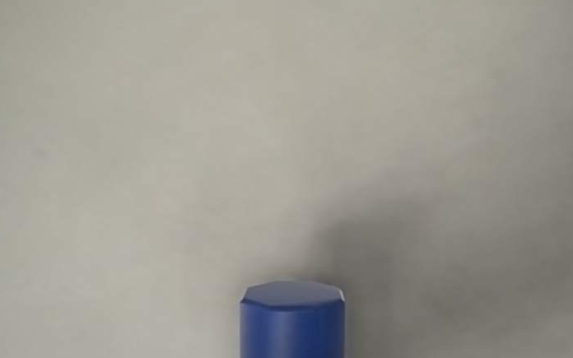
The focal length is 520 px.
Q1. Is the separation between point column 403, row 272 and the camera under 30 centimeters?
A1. yes

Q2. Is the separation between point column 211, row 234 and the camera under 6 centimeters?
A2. no

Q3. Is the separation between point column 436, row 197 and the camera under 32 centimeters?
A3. yes

